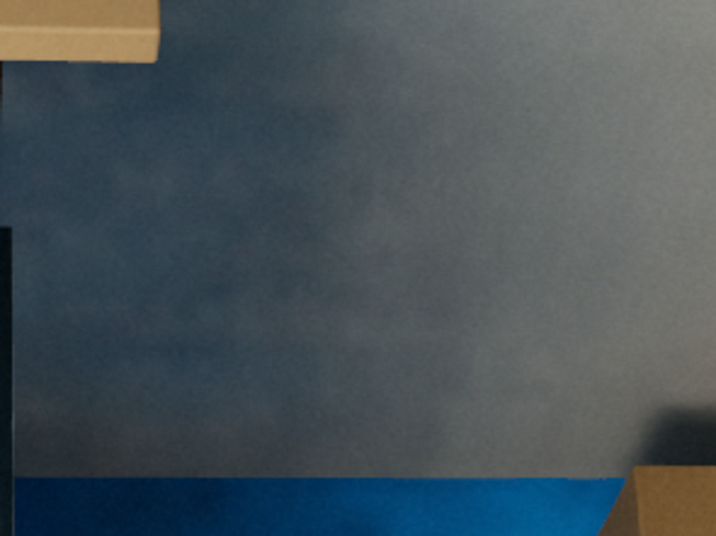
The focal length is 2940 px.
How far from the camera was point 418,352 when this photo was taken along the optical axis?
2.358 meters

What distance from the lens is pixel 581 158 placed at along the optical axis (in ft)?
6.874

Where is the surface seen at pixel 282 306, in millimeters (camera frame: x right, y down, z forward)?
(-58, 30, 2273)

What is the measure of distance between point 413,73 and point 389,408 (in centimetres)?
52.9

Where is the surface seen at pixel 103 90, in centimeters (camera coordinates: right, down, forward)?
(-17.1, -11.9, 197.7)

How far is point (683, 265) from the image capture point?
7.379ft

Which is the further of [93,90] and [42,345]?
[42,345]

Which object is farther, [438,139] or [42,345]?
[42,345]

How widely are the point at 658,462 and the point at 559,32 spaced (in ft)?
2.367

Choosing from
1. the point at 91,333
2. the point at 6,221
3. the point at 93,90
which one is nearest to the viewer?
the point at 93,90

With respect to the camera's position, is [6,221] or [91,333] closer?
[6,221]

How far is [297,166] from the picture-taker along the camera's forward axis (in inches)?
81.94

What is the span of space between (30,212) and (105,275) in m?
0.113

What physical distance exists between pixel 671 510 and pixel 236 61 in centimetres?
55.1

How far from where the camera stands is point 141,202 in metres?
2.115

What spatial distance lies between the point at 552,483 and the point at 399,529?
0.146m

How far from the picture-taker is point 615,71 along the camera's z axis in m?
1.993

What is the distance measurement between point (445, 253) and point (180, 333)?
0.766 feet

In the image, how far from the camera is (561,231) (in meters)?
2.190

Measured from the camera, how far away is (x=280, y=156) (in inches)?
81.41

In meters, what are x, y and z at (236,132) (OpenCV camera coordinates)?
(-0.084, -0.094, 2.035)

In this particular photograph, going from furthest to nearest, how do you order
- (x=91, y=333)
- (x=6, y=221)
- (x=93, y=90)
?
(x=91, y=333), (x=6, y=221), (x=93, y=90)

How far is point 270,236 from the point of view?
2171 mm
